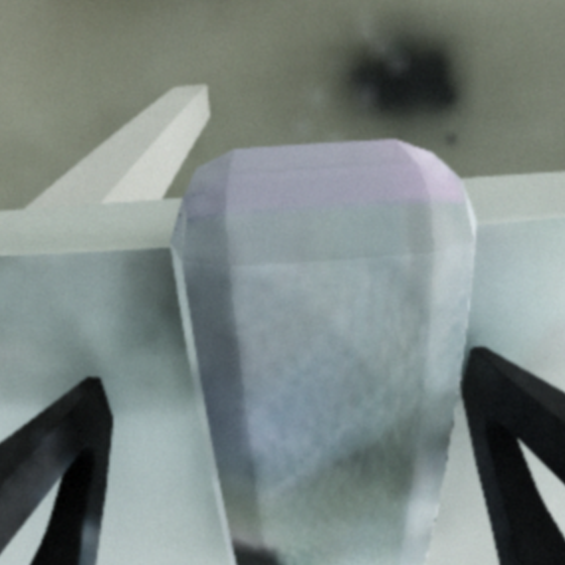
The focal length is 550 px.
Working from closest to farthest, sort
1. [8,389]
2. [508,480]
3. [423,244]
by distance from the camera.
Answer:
[423,244] < [508,480] < [8,389]

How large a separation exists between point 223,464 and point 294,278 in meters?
0.037

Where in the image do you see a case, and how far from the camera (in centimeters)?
(322, 359), 7.4 centimeters

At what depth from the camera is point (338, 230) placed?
67 mm

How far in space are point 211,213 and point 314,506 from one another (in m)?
0.054

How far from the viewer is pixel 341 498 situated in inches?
3.46

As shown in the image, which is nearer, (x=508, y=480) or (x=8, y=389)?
(x=508, y=480)

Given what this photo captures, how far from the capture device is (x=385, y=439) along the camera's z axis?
0.268 ft

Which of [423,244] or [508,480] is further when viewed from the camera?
[508,480]

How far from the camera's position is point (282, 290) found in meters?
0.069

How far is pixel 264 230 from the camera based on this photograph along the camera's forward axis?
67 mm

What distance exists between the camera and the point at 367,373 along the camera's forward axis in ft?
0.247

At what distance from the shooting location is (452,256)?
0.225 ft

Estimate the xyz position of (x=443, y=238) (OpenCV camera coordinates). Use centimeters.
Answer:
(2.0, -0.5, 6.7)

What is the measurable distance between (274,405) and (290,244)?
25 millimetres

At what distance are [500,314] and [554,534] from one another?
0.155 feet

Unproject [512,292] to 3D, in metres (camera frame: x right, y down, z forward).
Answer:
(0.048, 0.003, 0.108)

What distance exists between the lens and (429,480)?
3.50 inches
